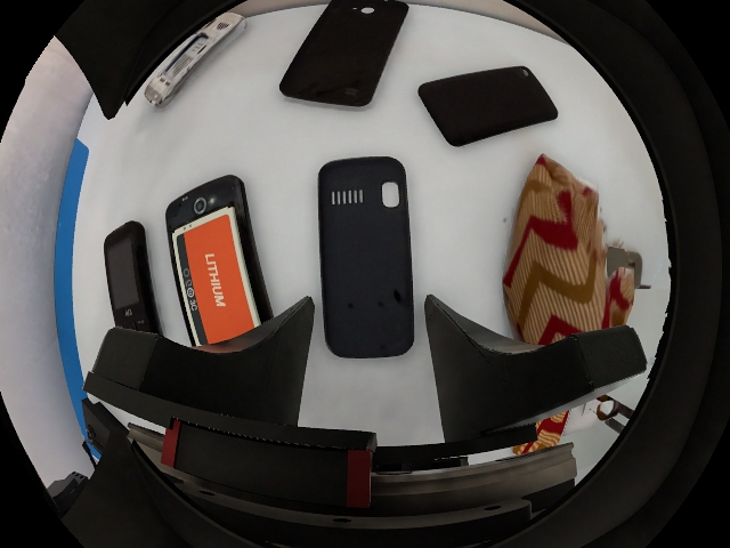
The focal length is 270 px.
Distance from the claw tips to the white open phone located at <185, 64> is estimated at 0.27 metres.
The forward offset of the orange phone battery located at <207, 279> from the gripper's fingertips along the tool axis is 0.01 metres.
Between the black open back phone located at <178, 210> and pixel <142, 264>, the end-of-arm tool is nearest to the black open back phone located at <178, 210>.
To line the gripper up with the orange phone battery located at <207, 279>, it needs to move 0.10 metres to the left.
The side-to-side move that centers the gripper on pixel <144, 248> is 0.17 metres to the left.
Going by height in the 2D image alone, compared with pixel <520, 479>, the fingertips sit higher.
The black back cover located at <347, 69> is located 0.16 metres from the end effector's fingertips.
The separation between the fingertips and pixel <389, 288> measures 0.02 metres.
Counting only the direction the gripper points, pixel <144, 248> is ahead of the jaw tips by 0.03 metres.
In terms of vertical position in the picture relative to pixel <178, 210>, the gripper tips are further down.
